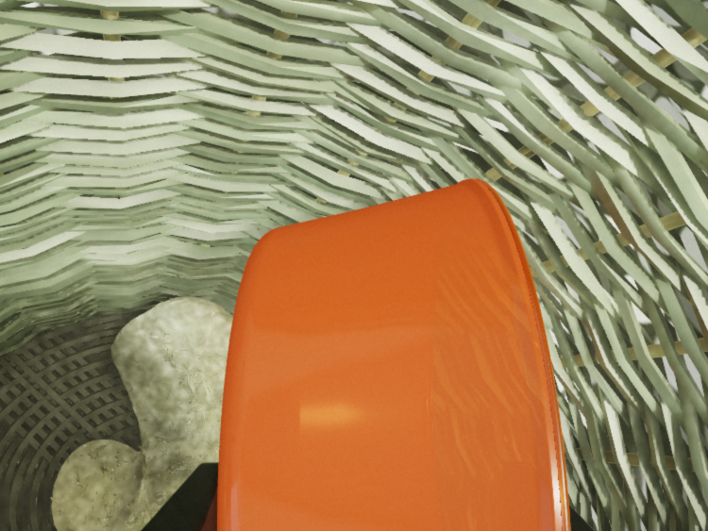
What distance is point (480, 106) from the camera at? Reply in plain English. About 125 millimeters from the camera.
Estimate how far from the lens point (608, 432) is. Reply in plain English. I'd estimate 153 millimeters.
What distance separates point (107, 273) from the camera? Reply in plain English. I'd say 209 millimeters.
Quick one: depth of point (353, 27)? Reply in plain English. Looks like 114 millimeters.
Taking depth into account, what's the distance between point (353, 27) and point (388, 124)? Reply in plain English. ~28 millimeters
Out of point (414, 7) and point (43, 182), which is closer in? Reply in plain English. Pretty sure it's point (414, 7).
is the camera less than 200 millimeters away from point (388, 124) Yes
